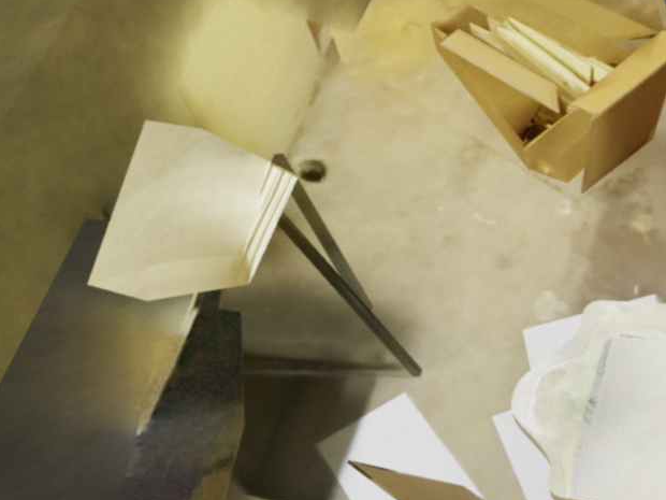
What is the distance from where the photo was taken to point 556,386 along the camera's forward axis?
6.789ft

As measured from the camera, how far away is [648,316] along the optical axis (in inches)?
83.27

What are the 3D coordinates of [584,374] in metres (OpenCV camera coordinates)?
(0.380, 0.188, 2.071)

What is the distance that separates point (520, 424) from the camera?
2.04m

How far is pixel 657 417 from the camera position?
199.1 cm

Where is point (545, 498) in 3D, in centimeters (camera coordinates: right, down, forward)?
(46.5, 54.3, 300.8)

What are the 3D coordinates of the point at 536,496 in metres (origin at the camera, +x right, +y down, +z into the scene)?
(0.447, 0.540, 3.017)

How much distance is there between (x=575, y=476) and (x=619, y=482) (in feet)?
0.20

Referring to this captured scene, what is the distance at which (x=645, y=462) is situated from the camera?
194.6cm

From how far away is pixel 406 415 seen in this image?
10.648 feet

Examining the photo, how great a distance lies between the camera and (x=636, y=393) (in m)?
2.03

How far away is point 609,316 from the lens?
83.97 inches

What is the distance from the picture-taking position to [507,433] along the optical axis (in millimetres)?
3143
